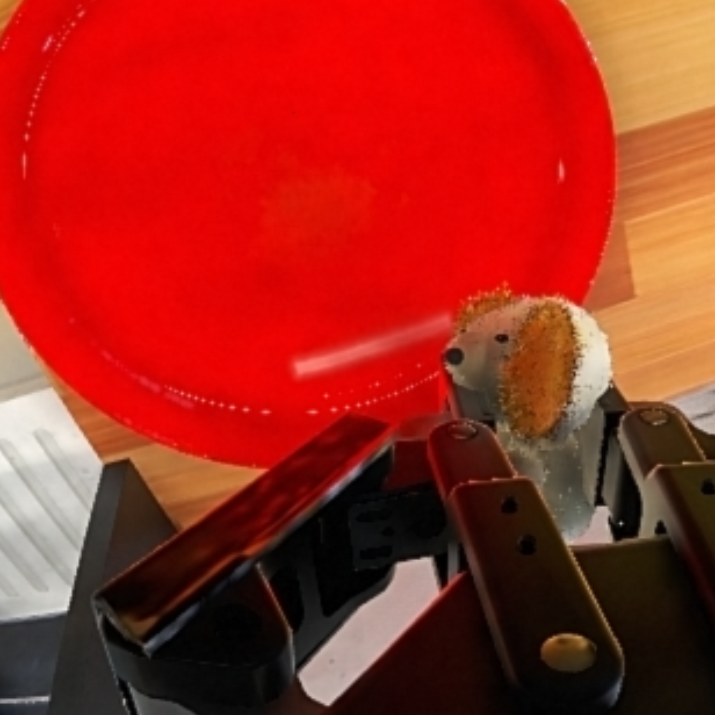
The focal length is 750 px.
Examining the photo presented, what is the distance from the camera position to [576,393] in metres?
0.137

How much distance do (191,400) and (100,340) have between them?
3.7 cm

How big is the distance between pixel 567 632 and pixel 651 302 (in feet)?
0.624

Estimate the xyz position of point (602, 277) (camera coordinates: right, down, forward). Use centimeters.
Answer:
(8.1, -2.5, 23.6)

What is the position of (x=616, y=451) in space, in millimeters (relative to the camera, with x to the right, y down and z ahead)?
(47, 18, 132)

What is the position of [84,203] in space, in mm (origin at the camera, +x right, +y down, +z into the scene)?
(-81, -44, 209)

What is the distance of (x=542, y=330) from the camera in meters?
0.131

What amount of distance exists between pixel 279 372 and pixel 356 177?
0.238 ft

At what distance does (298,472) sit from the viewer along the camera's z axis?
0.110m

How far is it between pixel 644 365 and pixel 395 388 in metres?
0.091

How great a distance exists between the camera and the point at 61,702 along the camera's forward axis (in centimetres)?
19.0

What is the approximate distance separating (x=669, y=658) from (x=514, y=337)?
75 mm

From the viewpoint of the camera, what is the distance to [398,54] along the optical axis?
0.188 meters

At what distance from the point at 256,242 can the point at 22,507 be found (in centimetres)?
16.0

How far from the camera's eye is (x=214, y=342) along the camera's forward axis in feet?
0.780

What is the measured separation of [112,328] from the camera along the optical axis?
0.234m

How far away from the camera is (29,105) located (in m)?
0.190

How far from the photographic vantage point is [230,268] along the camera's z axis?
0.727 feet
